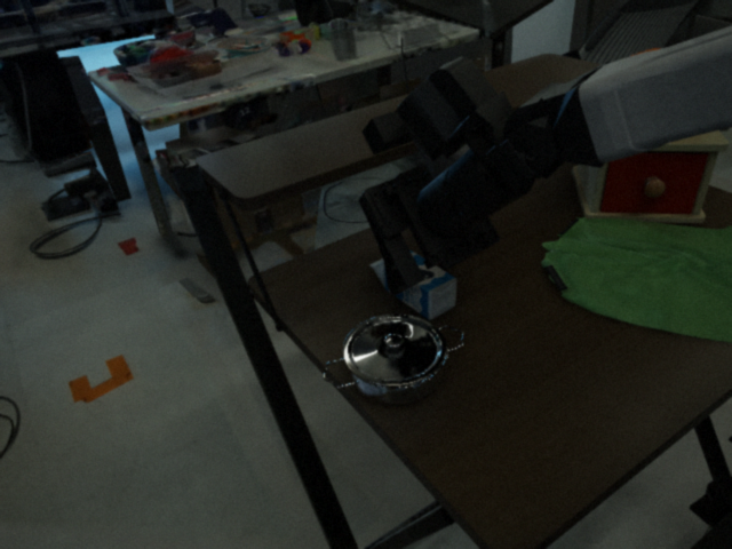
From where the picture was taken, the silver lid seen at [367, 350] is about 559mm away.
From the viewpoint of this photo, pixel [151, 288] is 1918mm away.
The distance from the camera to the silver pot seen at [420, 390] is 534mm.
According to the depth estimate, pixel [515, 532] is 436mm from the camera.
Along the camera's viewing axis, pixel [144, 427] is 1453mm out.
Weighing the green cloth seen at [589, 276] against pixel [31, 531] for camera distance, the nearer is the green cloth seen at [589, 276].
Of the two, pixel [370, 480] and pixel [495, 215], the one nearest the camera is pixel [495, 215].
